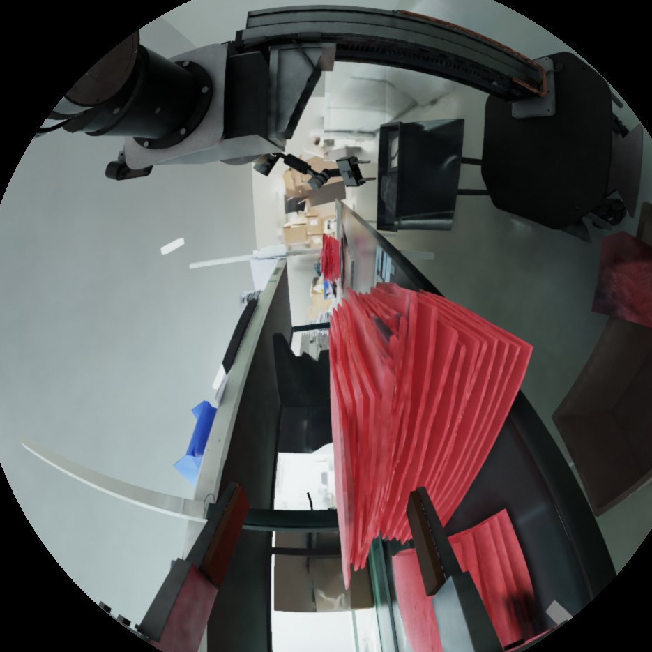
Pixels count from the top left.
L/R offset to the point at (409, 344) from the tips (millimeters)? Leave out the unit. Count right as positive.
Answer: 48
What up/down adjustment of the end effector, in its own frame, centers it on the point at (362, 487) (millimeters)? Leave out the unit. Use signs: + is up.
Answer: -23
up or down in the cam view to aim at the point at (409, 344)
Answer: up
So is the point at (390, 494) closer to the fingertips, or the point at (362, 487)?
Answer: point at (362, 487)
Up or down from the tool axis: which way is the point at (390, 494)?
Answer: down
